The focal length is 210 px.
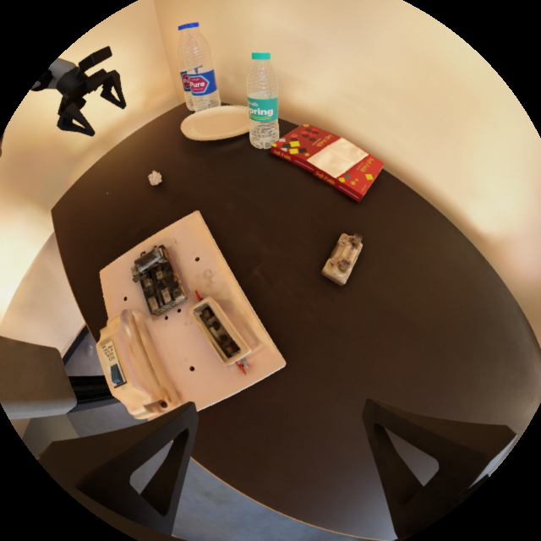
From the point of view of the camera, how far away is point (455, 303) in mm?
268

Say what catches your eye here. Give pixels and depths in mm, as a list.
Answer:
- switchboard [199,352]: 212 mm
- fuse carrier [350,248]: 282 mm
- red tissue box [302,146]: 369 mm
- clear bottle [267,129]: 343 mm

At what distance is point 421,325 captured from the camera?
25.7 centimetres

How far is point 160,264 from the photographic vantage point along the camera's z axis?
23.5cm

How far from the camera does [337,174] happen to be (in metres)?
0.34

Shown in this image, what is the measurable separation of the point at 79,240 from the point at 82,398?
1.607 feet

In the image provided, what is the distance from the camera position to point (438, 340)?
247 mm

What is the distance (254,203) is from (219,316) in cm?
21.3

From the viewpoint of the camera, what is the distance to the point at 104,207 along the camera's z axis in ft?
1.14

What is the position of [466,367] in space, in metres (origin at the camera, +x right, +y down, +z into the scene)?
(0.351, 0.173, 0.223)

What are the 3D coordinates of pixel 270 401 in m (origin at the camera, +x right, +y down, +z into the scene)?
(-0.001, 0.165, 0.226)

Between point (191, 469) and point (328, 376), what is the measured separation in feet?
4.59

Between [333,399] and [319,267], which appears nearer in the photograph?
[333,399]

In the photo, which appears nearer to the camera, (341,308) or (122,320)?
(122,320)

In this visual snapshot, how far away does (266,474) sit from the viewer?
0.18 m

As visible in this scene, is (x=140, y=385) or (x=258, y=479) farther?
(x=258, y=479)

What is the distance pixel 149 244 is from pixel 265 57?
0.35m

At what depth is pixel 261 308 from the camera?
27.1 cm
